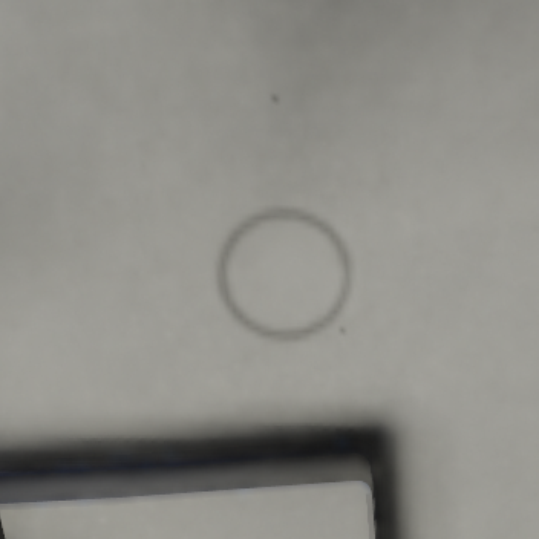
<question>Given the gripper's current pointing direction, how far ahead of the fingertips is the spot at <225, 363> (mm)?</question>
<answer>42 mm</answer>
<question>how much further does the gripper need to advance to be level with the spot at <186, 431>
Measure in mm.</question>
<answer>40 mm</answer>
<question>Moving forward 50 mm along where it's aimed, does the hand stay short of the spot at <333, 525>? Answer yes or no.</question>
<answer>no</answer>
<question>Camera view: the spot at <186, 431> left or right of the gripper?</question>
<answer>left</answer>
